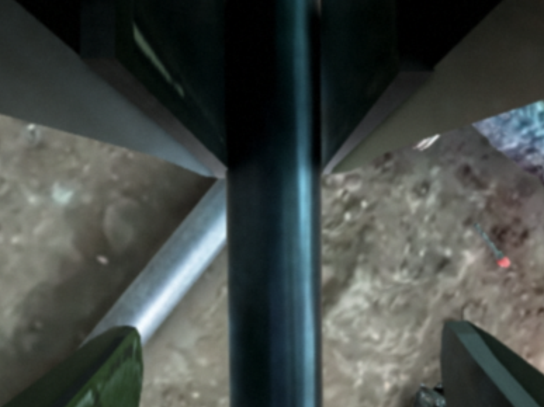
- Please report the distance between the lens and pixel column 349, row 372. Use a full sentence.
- Pixel column 349, row 372 appears at a camera distance of 222 mm.
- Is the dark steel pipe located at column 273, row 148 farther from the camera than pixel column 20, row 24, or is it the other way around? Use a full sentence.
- Seen from the camera, of the dark steel pipe located at column 273, row 148 and pixel column 20, row 24 the further one is the dark steel pipe located at column 273, row 148.
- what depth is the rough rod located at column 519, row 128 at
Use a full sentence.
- Measured from the camera, the rough rod located at column 519, row 128 is 198 mm away.
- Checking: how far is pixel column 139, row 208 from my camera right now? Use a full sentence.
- The scene depth at pixel column 139, row 208 is 219 mm.
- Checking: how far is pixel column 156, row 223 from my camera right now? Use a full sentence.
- Looking through the camera, pixel column 156, row 223 is about 221 mm away.
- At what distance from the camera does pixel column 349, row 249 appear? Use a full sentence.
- The z-distance from the camera to pixel column 349, row 249 is 223 mm.
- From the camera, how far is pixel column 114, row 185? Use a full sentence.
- Seen from the camera, pixel column 114, row 185 lies at a depth of 218 mm.
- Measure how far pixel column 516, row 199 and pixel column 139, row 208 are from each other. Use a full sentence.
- Between pixel column 516, row 199 and pixel column 139, row 208, the distance is 194 mm.
